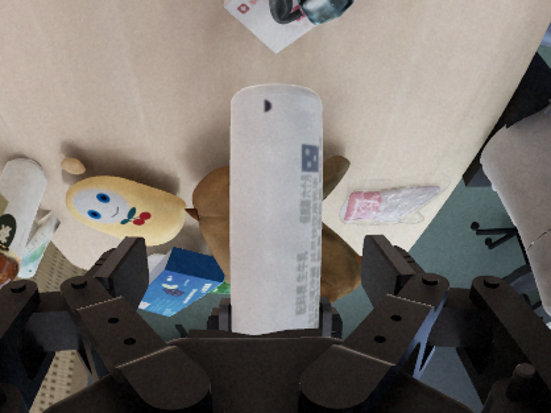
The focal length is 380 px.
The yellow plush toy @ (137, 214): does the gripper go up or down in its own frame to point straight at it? down
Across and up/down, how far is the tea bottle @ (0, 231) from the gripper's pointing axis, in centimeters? left 31.0, down 9.3
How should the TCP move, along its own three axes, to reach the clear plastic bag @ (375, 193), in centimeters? right 16.5, down 7.5, forward 34.7
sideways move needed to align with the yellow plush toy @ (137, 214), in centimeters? left 14.2
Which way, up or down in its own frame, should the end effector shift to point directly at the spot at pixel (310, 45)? up
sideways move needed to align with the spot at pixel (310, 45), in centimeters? right 5.2
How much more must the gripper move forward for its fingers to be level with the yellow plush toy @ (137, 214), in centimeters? 29.0
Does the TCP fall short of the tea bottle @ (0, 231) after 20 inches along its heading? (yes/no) No.
